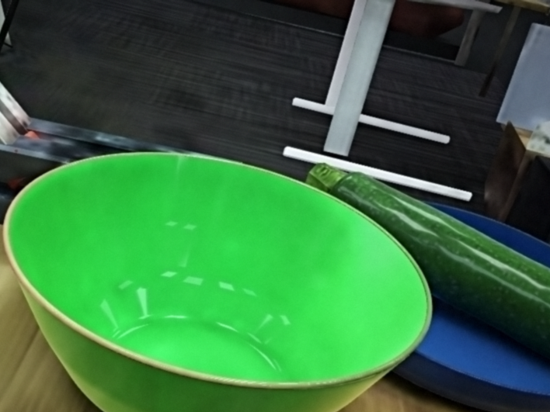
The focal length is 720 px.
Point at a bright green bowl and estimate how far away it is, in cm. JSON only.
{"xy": [151, 328], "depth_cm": 32.3}
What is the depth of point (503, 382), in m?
0.347
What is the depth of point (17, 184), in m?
0.360
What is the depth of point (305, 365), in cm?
31.1
